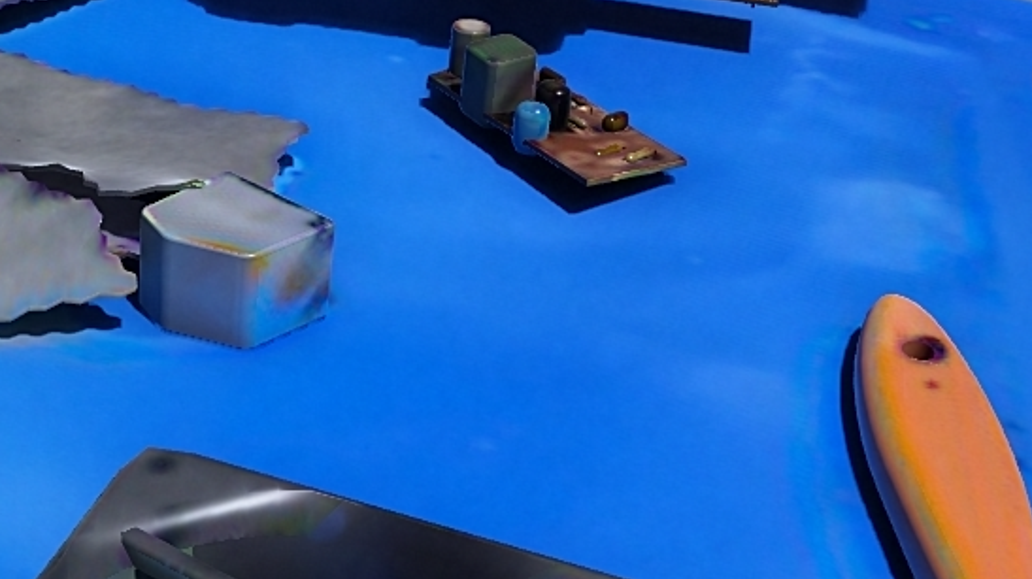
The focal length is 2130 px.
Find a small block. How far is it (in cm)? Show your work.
Location: (246, 287)
Opposite edges: (140, 252), (331, 268)
Apparent size = sqrt((331 - 140)^2 + (268 - 252)^2) = 192 px
Actual size ≈ 3.0 cm
Depth = focal length * actual size / apparent size = 2130 * 3.0 / 192 = 33.3 cm
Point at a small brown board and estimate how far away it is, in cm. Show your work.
Location: (491, 85)
Opposite edges: (528, 154), (572, 90)
Apparent size = sqrt((572 - 528)^2 + (154 - 90)^2) = 78 px
Actual size ≈ 1.5 cm
Depth = focal length * actual size / apparent size = 2130 * 1.5 / 78 = 41.0 cm
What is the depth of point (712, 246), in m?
0.367
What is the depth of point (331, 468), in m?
0.311
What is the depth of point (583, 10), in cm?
44.1
